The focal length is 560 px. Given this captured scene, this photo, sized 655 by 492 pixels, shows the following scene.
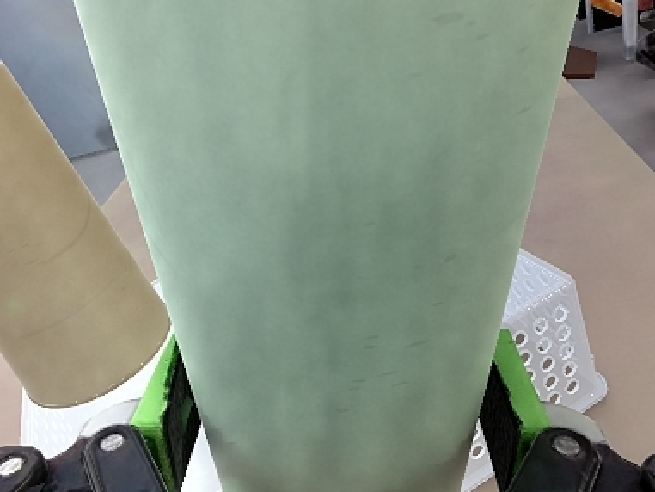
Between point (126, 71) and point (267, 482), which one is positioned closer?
point (126, 71)

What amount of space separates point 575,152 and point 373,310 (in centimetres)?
47.9

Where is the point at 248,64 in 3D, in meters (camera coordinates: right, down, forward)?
(-0.010, -0.022, 0.067)

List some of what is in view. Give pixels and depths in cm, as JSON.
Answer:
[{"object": "green cup", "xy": [291, 98], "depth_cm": 6.9}]

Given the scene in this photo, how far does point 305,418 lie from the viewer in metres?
0.104

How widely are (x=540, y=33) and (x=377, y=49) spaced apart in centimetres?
2.5

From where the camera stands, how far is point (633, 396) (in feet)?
0.958

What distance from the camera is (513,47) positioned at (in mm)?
73

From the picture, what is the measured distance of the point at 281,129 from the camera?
72mm

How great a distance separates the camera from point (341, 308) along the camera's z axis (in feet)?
0.289

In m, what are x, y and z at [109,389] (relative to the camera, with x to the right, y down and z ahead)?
(-0.112, 0.074, 0.287)

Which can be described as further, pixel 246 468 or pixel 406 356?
pixel 246 468

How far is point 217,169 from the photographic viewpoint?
0.078 metres

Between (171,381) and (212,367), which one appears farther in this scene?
(171,381)

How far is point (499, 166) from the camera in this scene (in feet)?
0.274

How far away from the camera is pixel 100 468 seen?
0.353 ft

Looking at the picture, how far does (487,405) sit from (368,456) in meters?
0.044
